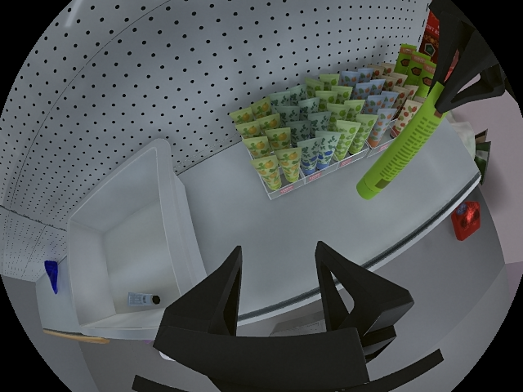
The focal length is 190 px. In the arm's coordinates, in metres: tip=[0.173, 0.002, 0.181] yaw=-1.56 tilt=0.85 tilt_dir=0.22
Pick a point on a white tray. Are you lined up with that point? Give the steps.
White tray: pixel (145, 233)
Where the gripper would land if it went straight down: (294, 255)
Error right in the image: about -0.335 m
Error up in the image: about 0.036 m
Image right, in the arm's axes = (cos(yaw), sin(yaw)) = (cos(-1.56), sin(-1.56)) = (0.011, -1.000)
Image up, in the arm's axes = (-sin(yaw), cos(yaw)) = (1.000, 0.011)
Move = error right * image right + error up * image up = -0.335 * (0.011, -1.000) + 0.036 * (1.000, 0.011) = (0.032, 0.335) m
Target = tip + move = (0.173, 0.002) + (0.032, 0.335) = (0.205, 0.337) m
Length of the move = sqrt(0.032^2 + 0.335^2) = 0.337 m
Lined up (within 0.02 m)? 0.337 >= 0.02, so no
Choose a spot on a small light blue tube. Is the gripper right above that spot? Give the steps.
Small light blue tube: pixel (140, 298)
Where the gripper would land if it went straight down: (294, 255)
Error right in the image: about -0.322 m
Error up in the image: about -0.118 m
Image right, in the arm's axes = (cos(yaw), sin(yaw)) = (cos(-1.56), sin(-1.56)) = (0.011, -1.000)
Image up, in the arm's axes = (-sin(yaw), cos(yaw)) = (1.000, 0.011)
Move = error right * image right + error up * image up = -0.322 * (0.011, -1.000) + (-0.118) * (1.000, 0.011) = (-0.122, 0.321) m
Target = tip + move = (0.173, 0.002) + (-0.122, 0.321) = (0.051, 0.323) m
Length of the move = sqrt((-0.122)^2 + 0.321^2) = 0.343 m
Lined up (within 0.02 m)? 0.343 >= 0.02, so no
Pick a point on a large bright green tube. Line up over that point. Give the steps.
Large bright green tube: pixel (426, 113)
Where the gripper would land if it went straight down: (294, 255)
Error right in the image: about 0.132 m
Error up in the image: about 0.090 m
Image right, in the arm's axes = (cos(yaw), sin(yaw)) = (cos(-1.56), sin(-1.56)) = (0.011, -1.000)
Image up, in the arm's axes = (-sin(yaw), cos(yaw)) = (1.000, 0.011)
Move = error right * image right + error up * image up = 0.132 * (0.011, -1.000) + 0.090 * (1.000, 0.011) = (0.091, -0.131) m
Target = tip + move = (0.173, 0.002) + (0.091, -0.131) = (0.264, -0.129) m
Length of the move = sqrt(0.091^2 + (-0.131)^2) = 0.160 m
Lined up already (within 0.02 m)? 0.160 >= 0.02, so no
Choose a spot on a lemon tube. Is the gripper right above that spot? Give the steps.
Lemon tube: pixel (254, 145)
Where the gripper would land if it went straight down: (294, 255)
Error right in the image: about -0.043 m
Error up in the image: about 0.149 m
Image right, in the arm's axes = (cos(yaw), sin(yaw)) = (cos(-1.56), sin(-1.56)) = (0.011, -1.000)
Image up, in the arm's axes = (-sin(yaw), cos(yaw)) = (1.000, 0.011)
Move = error right * image right + error up * image up = -0.043 * (0.011, -1.000) + 0.149 * (1.000, 0.011) = (0.149, 0.045) m
Target = tip + move = (0.173, 0.002) + (0.149, 0.045) = (0.322, 0.047) m
Length of the move = sqrt(0.149^2 + 0.045^2) = 0.156 m
Lined up (within 0.02 m)? 0.156 >= 0.02, so no
